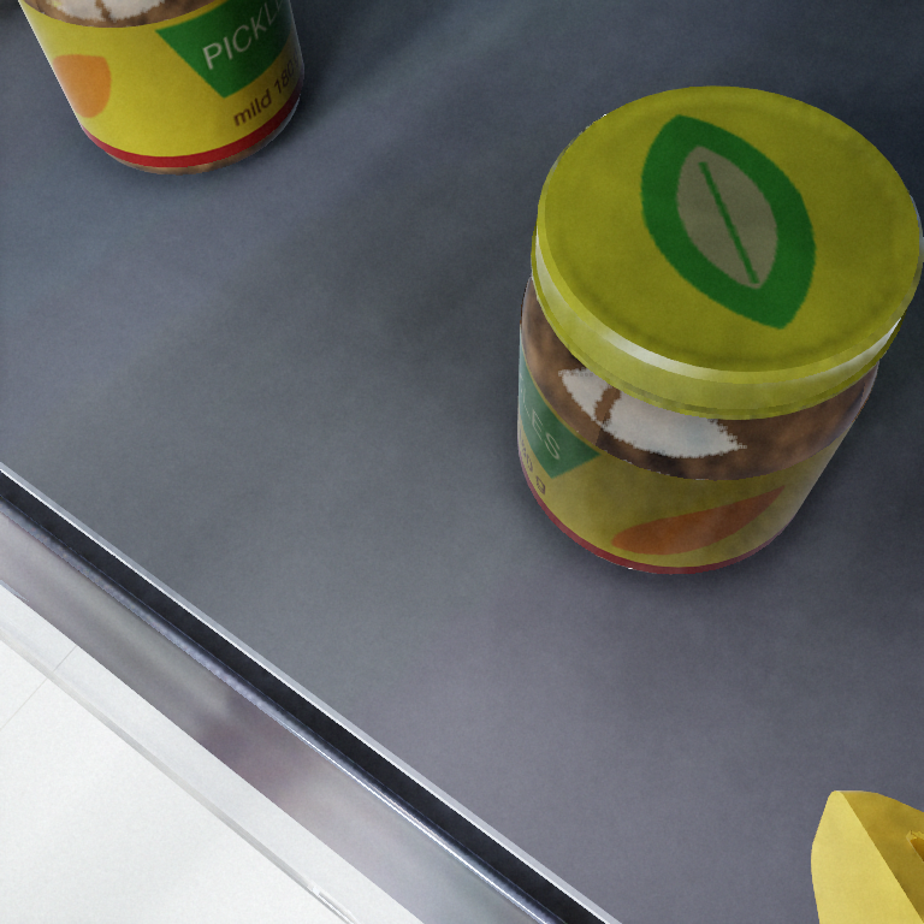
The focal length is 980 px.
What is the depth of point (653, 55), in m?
0.30
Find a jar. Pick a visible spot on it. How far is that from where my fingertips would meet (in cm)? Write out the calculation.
Where the fingertips would meet: at (384, 811), depth ≈ 10.6 cm
Jar: at (639, 409), depth ≈ 16.5 cm
Forward = object depth − fingertip depth = 16.5 − 10.6 = 5.9 cm
Right of the fingertips ≈ 3.8 cm
Down from the fingertips ≈ -4.6 cm
Total distance = √(forward² + right² + down²) = √(5.9² + 3.8² + (-4.6)²) = 8.4 cm
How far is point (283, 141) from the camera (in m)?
0.29
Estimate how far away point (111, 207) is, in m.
0.28
